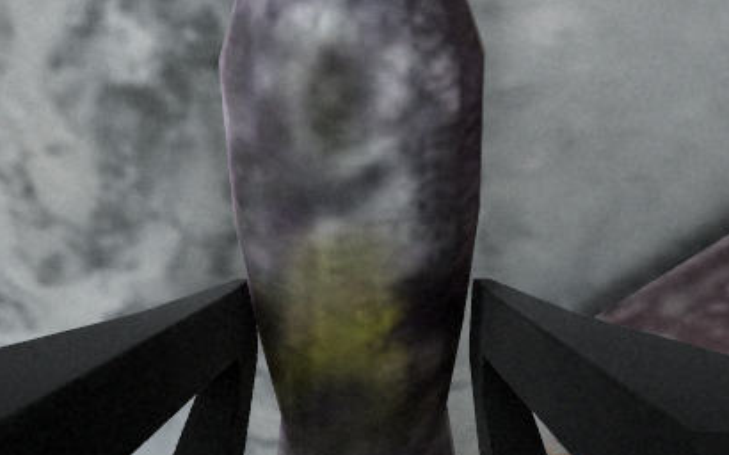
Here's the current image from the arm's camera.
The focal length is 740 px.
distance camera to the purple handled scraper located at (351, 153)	9.0 cm.
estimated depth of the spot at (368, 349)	10.5 cm.
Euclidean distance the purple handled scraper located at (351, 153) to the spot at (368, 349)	3.1 cm.
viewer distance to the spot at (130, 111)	14.2 cm.
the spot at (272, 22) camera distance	8.5 cm.
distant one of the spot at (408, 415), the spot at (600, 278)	The spot at (600, 278).
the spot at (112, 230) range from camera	15.5 cm.
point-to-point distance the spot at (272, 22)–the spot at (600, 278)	10.1 cm.
